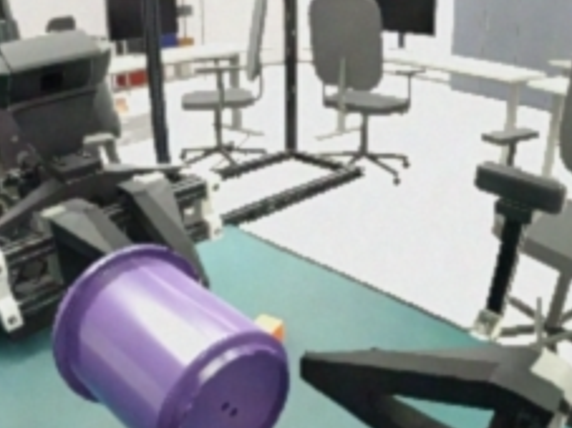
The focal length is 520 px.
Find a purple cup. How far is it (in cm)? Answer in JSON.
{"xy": [172, 331], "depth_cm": 16.4}
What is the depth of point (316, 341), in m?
0.508
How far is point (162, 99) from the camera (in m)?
0.748
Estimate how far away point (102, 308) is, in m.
0.181
